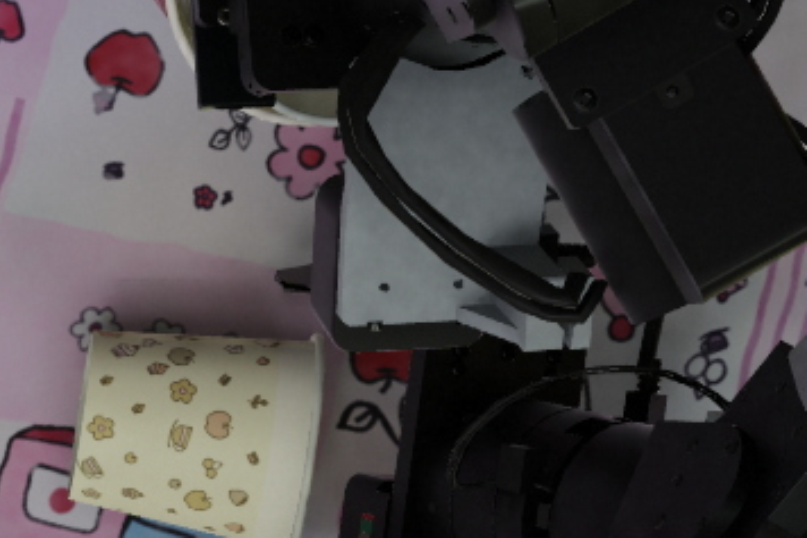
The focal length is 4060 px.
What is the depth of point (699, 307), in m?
1.324
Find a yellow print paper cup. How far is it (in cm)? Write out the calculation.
Position in the image: (241, 418)
Endpoints: (77, 414), (317, 440)
Size in pixels = √((317 − 77)² + (440 − 414)²) = 241 px
Physical size ≈ 7.4 cm
Depth = focal length × physical size / size in pixels = 4060 × 7.4 / 241 = 124.7 cm
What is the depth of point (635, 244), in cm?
94.7
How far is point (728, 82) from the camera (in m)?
0.927
